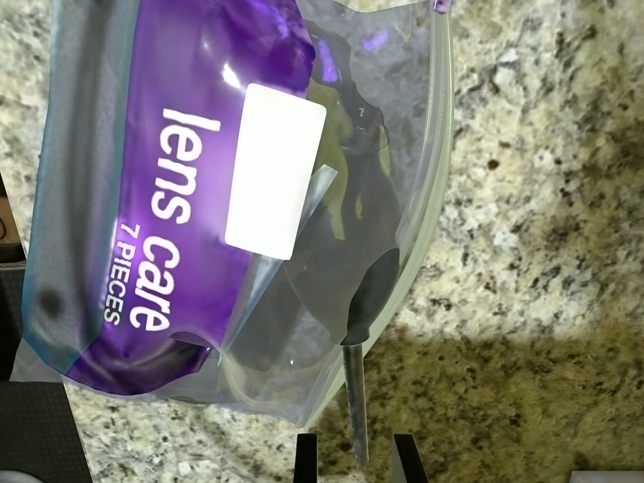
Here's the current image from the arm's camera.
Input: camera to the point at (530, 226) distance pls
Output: ~17.7 cm
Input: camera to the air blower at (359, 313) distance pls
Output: ~13.2 cm
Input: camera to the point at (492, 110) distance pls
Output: ~16.2 cm
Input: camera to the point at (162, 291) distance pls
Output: ~12.3 cm
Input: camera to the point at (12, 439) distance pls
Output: ~125.1 cm
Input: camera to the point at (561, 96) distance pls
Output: ~16.0 cm
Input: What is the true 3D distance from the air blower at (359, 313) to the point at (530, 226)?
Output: ~11.0 cm
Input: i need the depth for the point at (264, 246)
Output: ~11.1 cm
